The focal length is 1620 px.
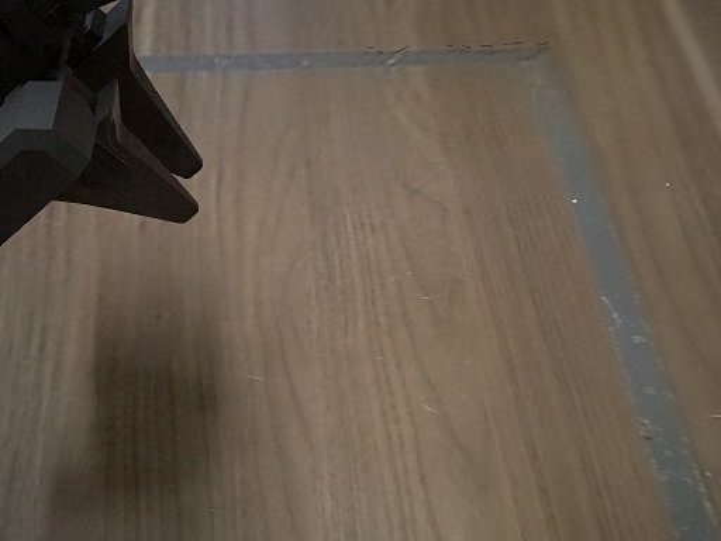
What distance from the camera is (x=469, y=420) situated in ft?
2.43

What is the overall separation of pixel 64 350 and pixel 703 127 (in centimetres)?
40.2

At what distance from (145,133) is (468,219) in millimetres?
227

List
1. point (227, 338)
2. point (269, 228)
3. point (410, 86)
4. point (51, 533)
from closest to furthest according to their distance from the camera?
point (51, 533)
point (227, 338)
point (269, 228)
point (410, 86)

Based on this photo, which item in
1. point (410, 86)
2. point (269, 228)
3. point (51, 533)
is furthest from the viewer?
point (410, 86)

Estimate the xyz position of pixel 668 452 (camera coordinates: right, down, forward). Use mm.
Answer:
(138, 82, 726)

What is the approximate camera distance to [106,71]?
0.69 meters

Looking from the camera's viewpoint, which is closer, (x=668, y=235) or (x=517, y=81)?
(x=668, y=235)

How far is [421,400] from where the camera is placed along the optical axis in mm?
750

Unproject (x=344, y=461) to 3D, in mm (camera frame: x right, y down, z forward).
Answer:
(-7, 84, 717)

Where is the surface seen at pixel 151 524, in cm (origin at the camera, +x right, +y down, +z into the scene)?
(-8.8, 10.7, 68.4)

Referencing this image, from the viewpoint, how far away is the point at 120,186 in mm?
663

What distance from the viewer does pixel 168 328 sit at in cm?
78.9

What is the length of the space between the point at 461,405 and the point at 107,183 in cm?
19.9

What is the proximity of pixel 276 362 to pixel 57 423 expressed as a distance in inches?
4.22

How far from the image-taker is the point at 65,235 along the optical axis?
848 millimetres

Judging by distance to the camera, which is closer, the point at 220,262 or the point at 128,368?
the point at 128,368

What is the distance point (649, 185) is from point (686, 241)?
5.4cm

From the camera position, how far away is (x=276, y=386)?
756 mm

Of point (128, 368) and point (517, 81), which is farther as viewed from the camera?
point (517, 81)

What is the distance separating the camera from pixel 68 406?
74.2 cm

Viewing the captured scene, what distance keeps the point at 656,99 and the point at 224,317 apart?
32.6 centimetres

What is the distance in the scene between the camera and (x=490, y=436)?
2.402ft
